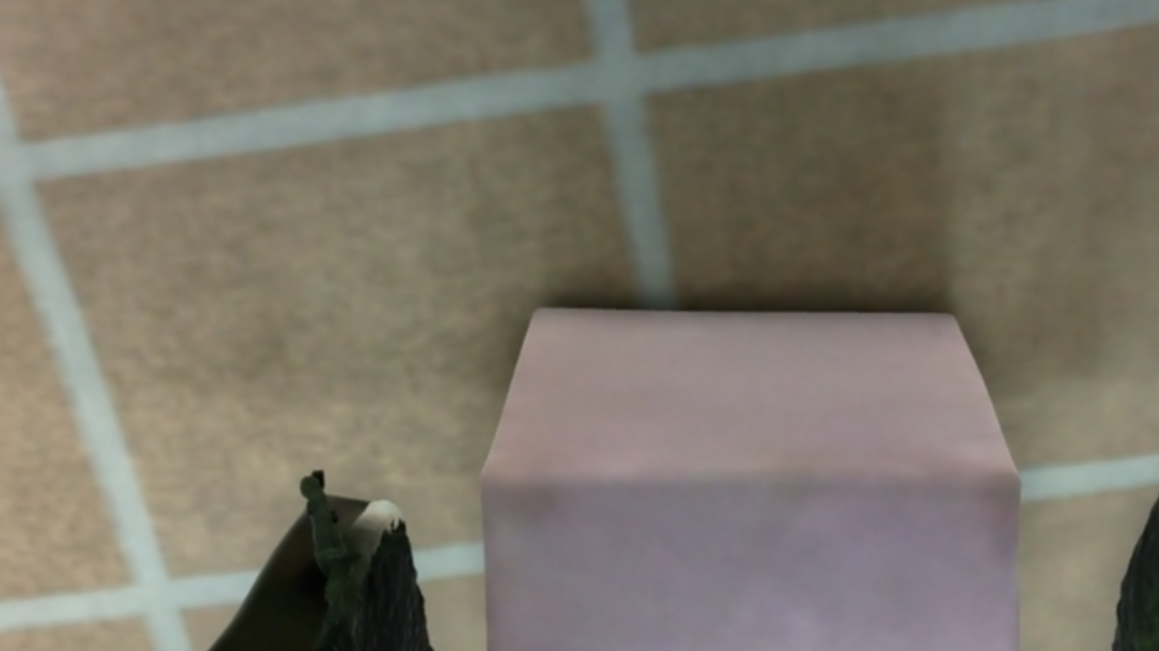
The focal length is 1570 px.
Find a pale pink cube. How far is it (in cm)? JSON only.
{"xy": [731, 526], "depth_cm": 9.5}
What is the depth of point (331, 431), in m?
0.131
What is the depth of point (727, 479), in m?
0.094
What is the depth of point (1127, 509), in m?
0.134
